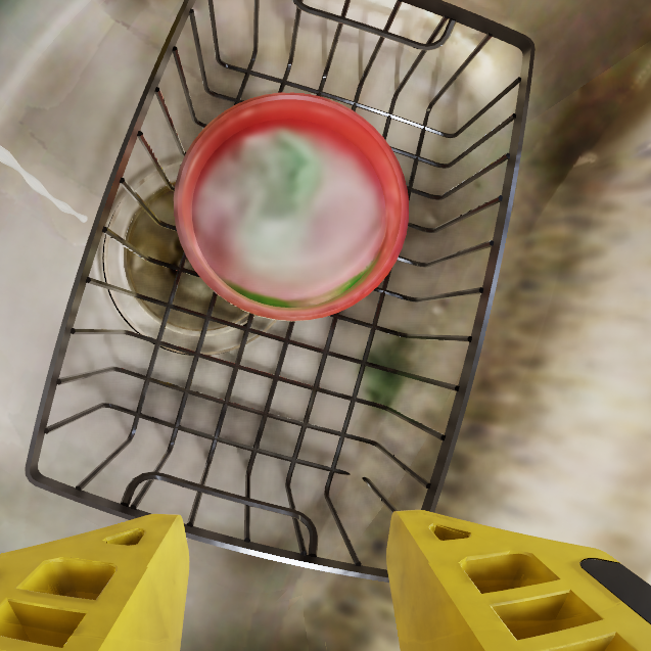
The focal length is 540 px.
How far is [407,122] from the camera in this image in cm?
31.0

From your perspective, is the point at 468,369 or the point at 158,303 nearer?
the point at 468,369

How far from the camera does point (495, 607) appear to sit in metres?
0.06

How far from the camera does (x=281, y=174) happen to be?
0.902 ft

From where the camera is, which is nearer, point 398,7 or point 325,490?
point 398,7

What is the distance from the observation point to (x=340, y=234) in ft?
0.91

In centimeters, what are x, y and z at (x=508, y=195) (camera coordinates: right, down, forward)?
(8.1, -5.6, 22.6)

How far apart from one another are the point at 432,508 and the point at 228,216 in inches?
6.72

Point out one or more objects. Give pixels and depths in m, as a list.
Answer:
- black wire basket (474, 356): 0.220 m

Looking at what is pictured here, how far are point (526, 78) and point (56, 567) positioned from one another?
26.1 centimetres

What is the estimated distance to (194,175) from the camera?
0.26m

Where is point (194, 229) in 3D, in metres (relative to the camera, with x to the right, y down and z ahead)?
(-0.066, -0.048, 0.266)

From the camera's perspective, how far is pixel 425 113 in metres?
0.31

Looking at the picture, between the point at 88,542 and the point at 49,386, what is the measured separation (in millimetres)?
141

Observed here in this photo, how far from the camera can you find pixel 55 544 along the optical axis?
2.77 inches

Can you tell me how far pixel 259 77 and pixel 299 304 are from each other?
141 millimetres

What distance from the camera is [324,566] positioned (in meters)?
0.21

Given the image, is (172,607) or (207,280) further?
(207,280)
